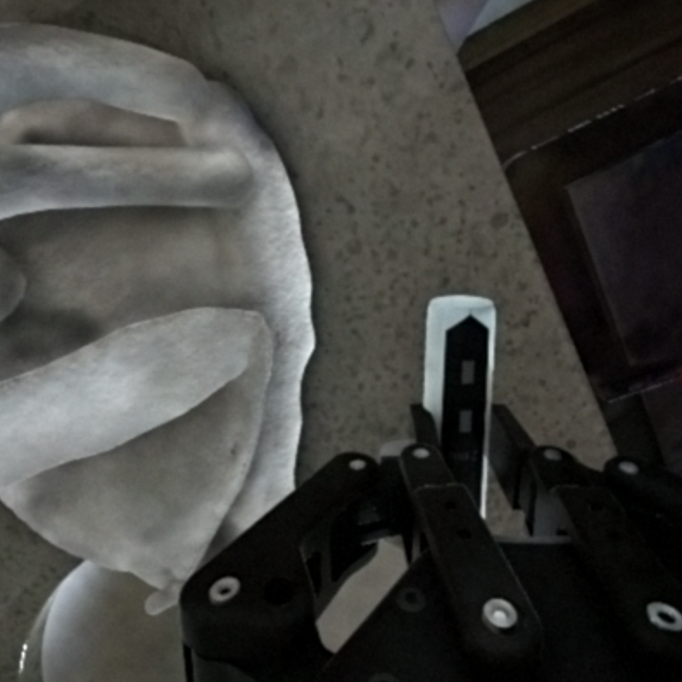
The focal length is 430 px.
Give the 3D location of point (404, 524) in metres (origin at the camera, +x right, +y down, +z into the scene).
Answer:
(0.018, 0.050, 0.120)

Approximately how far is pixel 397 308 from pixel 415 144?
76 millimetres

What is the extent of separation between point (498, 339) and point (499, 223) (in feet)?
0.19

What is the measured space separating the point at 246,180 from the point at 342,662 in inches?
6.24

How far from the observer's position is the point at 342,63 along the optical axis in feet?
0.58

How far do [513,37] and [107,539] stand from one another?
1072 millimetres

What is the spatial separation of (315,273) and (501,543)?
0.15 meters

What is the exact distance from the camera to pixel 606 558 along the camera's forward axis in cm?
7.7

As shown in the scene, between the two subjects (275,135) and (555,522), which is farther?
(275,135)

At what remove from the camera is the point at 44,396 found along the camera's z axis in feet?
0.56

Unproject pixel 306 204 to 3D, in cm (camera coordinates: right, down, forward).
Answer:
(-1.5, -6.4, 19.7)

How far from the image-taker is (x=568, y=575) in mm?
82

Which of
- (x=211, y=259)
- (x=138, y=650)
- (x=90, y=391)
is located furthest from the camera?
(x=138, y=650)

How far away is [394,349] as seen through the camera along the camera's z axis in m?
0.22

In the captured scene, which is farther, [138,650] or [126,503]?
[138,650]

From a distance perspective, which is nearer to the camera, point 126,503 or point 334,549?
point 334,549

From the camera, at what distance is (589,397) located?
219 millimetres

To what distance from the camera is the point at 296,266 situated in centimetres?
19.7

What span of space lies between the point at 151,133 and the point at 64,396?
110mm

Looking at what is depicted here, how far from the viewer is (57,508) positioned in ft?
0.78

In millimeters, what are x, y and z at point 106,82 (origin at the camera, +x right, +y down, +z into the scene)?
(-80, -90, 149)

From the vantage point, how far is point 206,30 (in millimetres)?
177

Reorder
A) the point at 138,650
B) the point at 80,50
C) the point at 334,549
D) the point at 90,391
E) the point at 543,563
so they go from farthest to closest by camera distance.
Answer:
the point at 138,650 → the point at 90,391 → the point at 80,50 → the point at 334,549 → the point at 543,563
